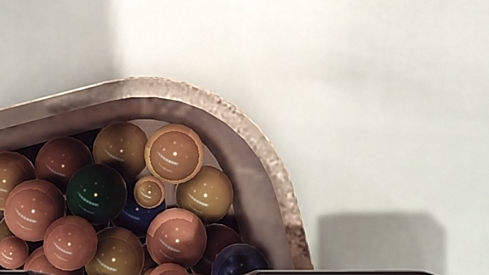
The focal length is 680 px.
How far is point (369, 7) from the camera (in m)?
0.224
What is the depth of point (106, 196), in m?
0.188
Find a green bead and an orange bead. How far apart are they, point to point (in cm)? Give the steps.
Green bead: at (102, 195), depth: about 18.7 cm
Orange bead: at (163, 147), depth: about 19.3 cm
Difference across the image: about 2.1 cm
Depth difference = 19.3 - 18.7 = 0.6 cm
Distance = sqrt(difference across the image^2 + depth difference^2) = sqrt(2.1^2 + 0.6^2) = 2.2 cm
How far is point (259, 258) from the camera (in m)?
0.188
